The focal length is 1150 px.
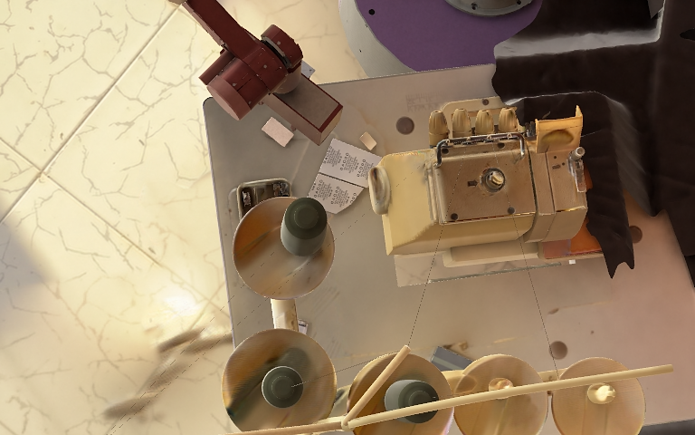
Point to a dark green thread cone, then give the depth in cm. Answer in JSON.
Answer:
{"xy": [282, 394], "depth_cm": 123.3}

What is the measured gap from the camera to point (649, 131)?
1680mm

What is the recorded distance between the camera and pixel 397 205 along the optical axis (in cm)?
151.1

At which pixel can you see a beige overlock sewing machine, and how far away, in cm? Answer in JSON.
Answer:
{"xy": [560, 222], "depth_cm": 149.0}

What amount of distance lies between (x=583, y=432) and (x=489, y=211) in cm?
30.2

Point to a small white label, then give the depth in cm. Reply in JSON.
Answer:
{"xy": [280, 133], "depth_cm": 165.6}

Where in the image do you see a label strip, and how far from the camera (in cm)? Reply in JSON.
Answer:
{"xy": [356, 163], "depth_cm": 165.6}

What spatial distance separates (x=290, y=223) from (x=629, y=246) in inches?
21.40

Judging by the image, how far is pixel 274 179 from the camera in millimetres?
1636

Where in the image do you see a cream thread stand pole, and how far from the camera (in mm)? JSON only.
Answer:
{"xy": [595, 379], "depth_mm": 1079}

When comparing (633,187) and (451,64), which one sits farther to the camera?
(451,64)

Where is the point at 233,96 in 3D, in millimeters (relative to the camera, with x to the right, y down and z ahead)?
(-124, -131, 1240)

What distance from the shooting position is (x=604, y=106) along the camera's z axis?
158.1 centimetres

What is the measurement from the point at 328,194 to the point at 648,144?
18.74 inches

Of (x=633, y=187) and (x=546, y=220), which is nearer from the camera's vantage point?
(x=546, y=220)

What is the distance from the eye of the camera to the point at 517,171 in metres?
1.46

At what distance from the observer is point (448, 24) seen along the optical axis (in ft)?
7.25

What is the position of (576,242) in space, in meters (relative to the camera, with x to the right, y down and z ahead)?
(0.312, 0.034, 1.559)

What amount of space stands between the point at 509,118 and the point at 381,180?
188 mm

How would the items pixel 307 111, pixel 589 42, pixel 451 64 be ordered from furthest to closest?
pixel 451 64 > pixel 589 42 > pixel 307 111

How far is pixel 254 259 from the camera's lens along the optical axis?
1409 millimetres

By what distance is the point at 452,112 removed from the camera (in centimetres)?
167.6
